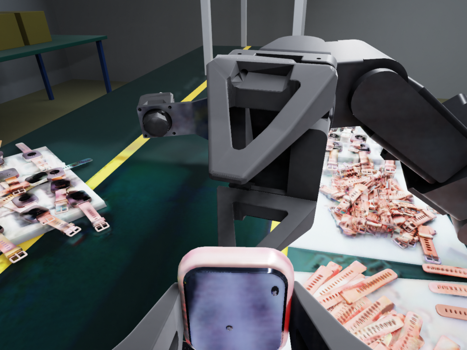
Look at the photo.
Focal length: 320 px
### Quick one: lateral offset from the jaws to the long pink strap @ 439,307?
Right by 0.265 m.

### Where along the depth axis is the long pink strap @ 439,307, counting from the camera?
0.402 m.

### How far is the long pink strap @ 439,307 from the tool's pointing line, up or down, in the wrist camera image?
Down by 0.235 m.

